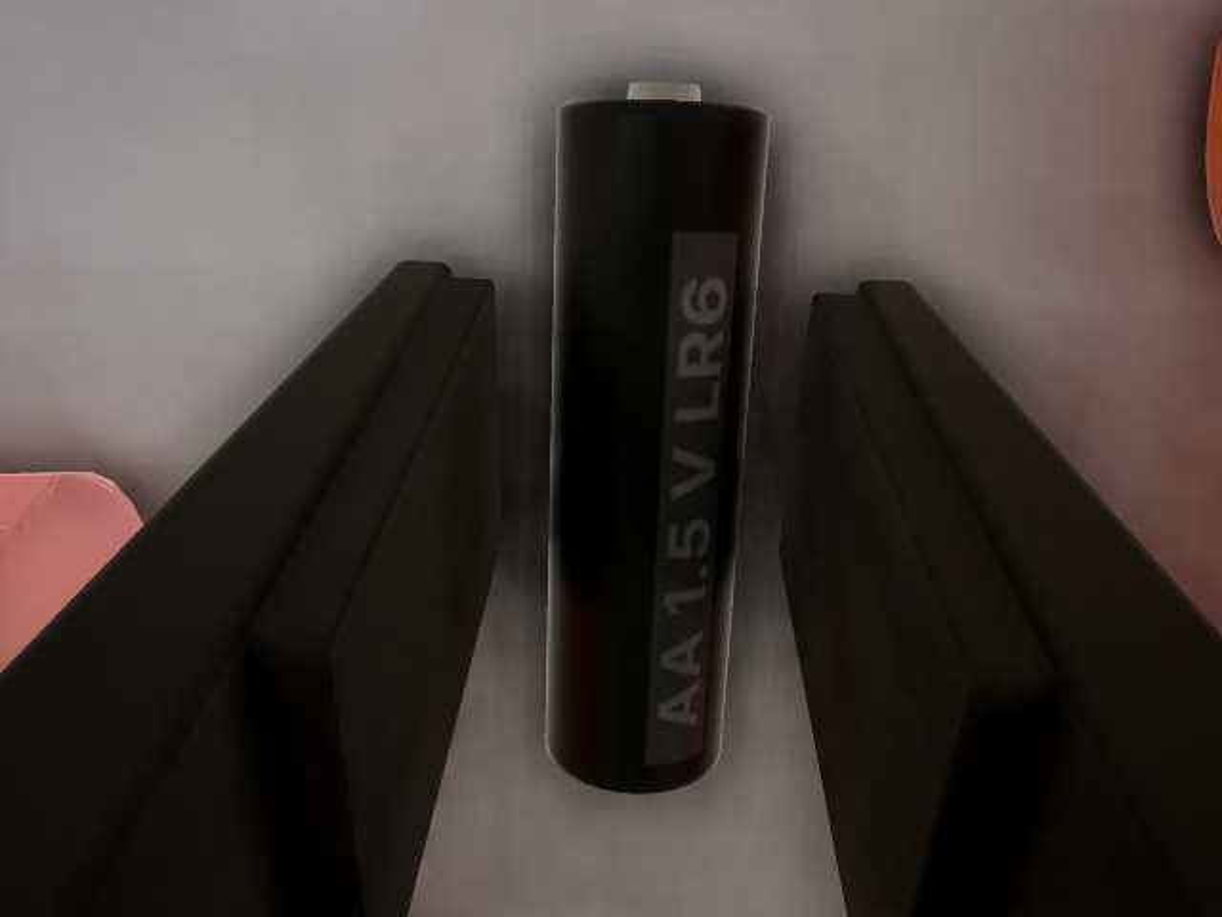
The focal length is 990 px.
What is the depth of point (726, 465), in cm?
6.8
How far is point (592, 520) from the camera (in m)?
0.068
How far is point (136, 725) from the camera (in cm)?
3.0
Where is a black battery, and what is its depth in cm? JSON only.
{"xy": [621, 543], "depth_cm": 6.7}
